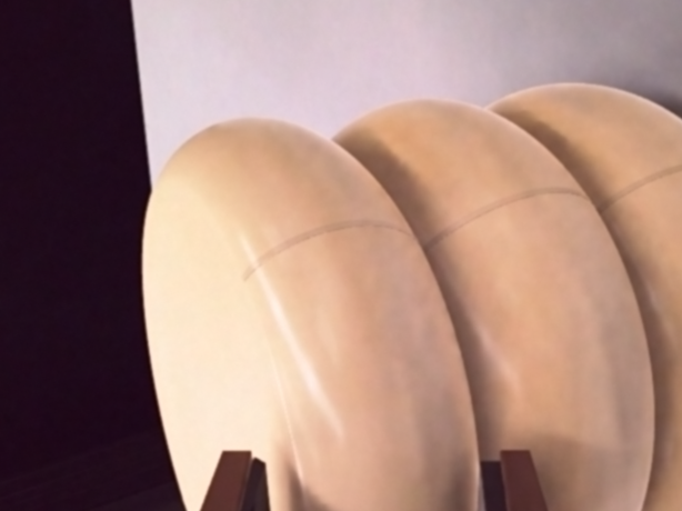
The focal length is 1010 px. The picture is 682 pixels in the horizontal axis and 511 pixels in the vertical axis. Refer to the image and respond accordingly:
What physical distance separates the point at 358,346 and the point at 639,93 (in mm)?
114

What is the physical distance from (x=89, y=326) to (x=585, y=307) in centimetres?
159.0

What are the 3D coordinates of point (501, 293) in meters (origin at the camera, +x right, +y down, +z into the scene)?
(0.024, 0.006, 0.151)

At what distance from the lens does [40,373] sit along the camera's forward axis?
1684mm

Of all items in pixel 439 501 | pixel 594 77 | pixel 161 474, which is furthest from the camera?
pixel 161 474

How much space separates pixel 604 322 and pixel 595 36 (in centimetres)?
9.9

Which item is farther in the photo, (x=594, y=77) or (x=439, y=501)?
(x=594, y=77)

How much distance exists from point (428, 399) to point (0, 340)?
61.03 inches

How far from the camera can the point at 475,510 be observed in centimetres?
14.9

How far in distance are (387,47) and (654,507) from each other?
0.601 feet

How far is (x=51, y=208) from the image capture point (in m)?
1.512

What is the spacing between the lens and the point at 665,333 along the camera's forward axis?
6.39 inches

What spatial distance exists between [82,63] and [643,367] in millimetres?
1369

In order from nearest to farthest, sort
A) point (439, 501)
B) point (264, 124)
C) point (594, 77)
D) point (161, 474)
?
point (439, 501)
point (264, 124)
point (594, 77)
point (161, 474)

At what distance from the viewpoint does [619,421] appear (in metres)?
0.151

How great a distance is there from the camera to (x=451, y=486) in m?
0.142

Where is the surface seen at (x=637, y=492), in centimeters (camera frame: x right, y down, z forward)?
(4.7, 3.8, 15.8)

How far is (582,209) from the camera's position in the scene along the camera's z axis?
6.30 inches

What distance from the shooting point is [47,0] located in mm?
1385

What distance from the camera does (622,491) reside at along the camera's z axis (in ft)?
0.507

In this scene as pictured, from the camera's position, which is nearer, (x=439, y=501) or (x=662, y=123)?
(x=439, y=501)

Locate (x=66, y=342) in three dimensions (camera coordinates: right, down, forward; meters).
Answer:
(-0.449, 0.144, 1.675)

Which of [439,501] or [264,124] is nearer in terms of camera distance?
[439,501]
